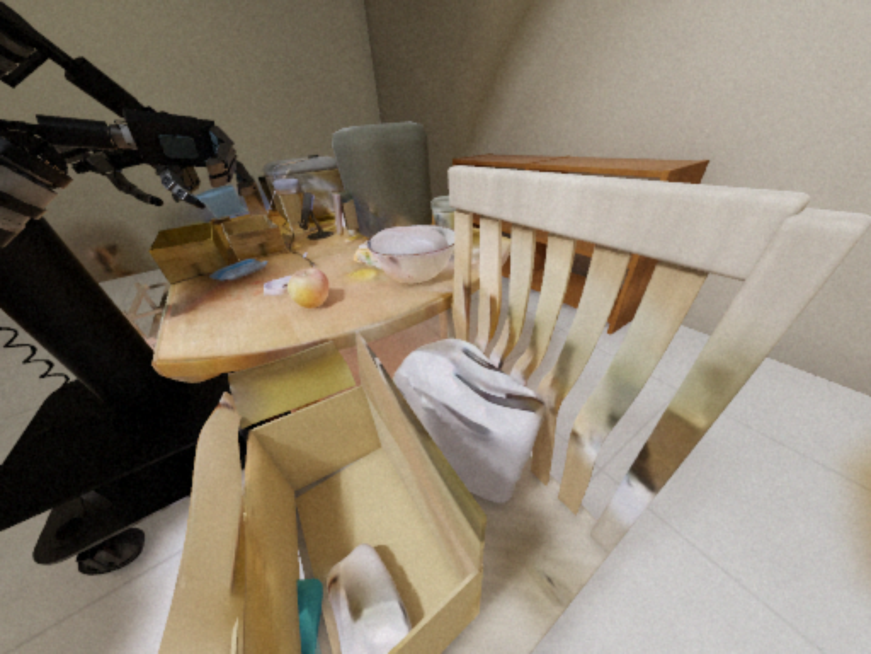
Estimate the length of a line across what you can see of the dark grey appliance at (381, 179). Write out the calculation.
Actual span: about 26.2 cm
Edge pixels: (342, 183), (430, 176)
Apparent span = sqrt((430 - 342)^2 + (183 - 176)^2) = 88 px
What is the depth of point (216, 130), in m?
0.65
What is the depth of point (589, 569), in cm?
44.5
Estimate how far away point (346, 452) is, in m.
0.59
